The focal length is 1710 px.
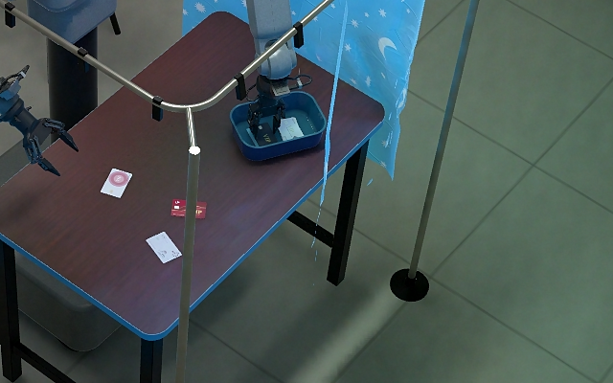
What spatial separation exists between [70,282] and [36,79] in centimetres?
157.1

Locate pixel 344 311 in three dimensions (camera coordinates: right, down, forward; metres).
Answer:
(0.113, 0.358, 5.094)

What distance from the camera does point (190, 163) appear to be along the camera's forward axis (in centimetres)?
336.0

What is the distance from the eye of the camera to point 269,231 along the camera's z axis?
4.322 m

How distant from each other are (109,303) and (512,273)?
5.170ft

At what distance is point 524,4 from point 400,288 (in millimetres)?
1381

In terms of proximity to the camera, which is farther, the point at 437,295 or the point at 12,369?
the point at 437,295

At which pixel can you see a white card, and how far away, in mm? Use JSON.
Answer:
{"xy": [156, 241], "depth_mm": 4256}

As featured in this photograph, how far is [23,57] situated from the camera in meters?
5.639

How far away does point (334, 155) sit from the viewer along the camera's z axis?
4498 millimetres

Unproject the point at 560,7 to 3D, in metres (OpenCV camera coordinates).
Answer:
(0.897, -0.650, 6.039)

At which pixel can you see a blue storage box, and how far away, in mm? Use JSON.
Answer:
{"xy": [312, 114], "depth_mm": 4537}

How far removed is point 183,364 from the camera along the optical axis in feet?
12.761

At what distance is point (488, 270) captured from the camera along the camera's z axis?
5246mm

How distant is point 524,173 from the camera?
5515 millimetres

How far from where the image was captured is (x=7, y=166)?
500.7 centimetres

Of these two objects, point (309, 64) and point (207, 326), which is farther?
point (207, 326)

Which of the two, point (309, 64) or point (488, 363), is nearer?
point (309, 64)

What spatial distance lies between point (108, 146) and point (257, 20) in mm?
561
